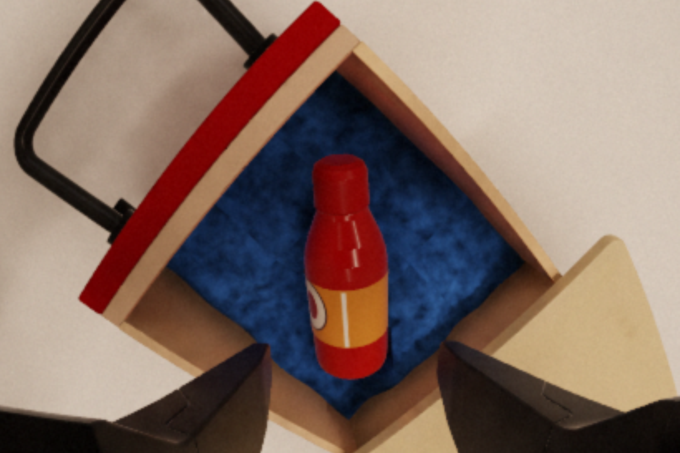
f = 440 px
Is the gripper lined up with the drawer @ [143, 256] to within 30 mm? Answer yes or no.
no
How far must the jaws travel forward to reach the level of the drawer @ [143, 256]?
About 15 mm.
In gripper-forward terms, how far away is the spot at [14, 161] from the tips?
Estimated 92 mm.
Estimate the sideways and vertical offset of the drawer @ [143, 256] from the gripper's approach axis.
Move 59 mm left and 24 mm up.
